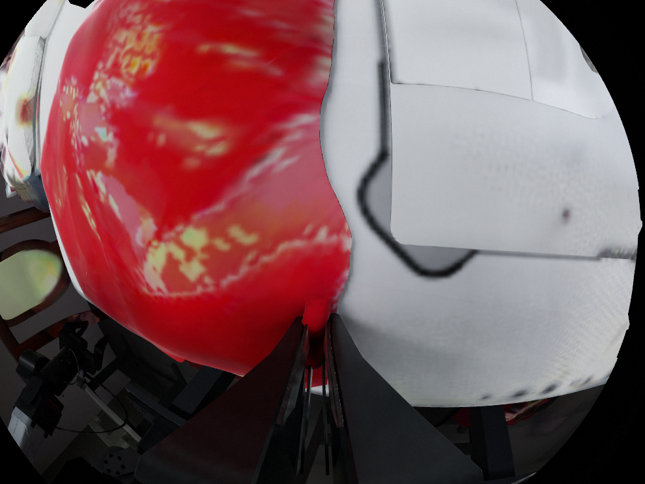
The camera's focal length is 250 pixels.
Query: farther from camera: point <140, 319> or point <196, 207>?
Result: point <140, 319>
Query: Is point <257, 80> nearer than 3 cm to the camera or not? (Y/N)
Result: N
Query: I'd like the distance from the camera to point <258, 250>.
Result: about 8.3 cm
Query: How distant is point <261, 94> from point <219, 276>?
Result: about 6.3 cm
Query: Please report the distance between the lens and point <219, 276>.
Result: about 8.5 cm
